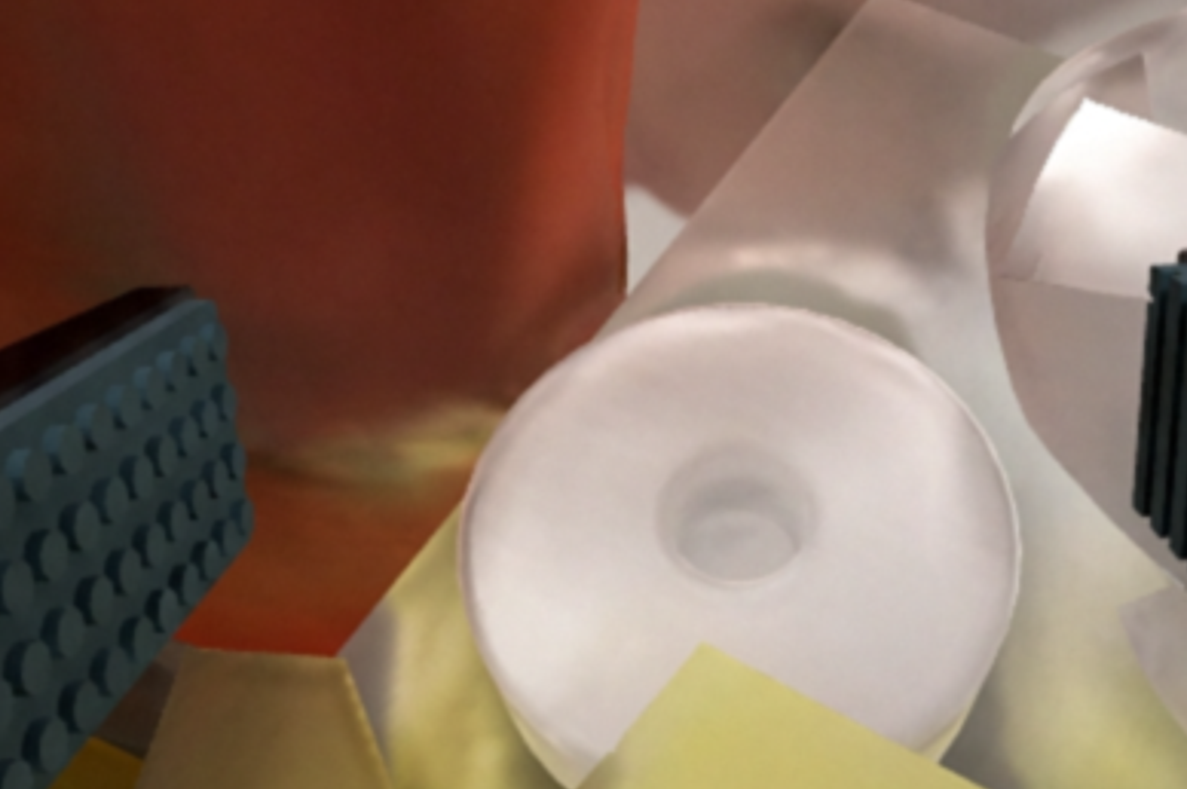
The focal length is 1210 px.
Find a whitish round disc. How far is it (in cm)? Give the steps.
Location: (647, 475)
Edges: (459, 563), (1015, 516)
Apparent size = √((1015 − 459)² + (563 − 516)²) = 558 px
True size ≈ 5.9 cm
Depth = focal length × true size ÷ apparent size = 1210 × 5.9 ÷ 558 = 12.8 cm
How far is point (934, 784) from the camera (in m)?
0.112
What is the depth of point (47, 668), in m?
0.071
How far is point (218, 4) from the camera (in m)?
0.112
